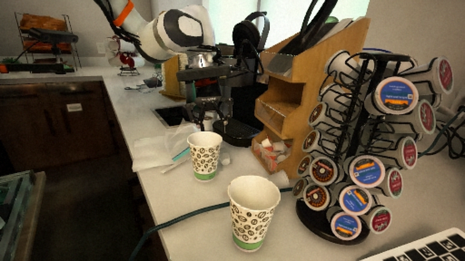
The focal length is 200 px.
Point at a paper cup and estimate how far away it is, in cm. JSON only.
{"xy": [256, 206], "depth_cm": 39.4}
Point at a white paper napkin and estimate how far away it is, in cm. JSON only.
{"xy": [147, 147], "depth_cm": 67.3}
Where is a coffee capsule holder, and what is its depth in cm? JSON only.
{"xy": [320, 217], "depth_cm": 42.0}
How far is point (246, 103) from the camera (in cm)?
78.2
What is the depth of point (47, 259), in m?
1.165
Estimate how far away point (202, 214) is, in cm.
43.4
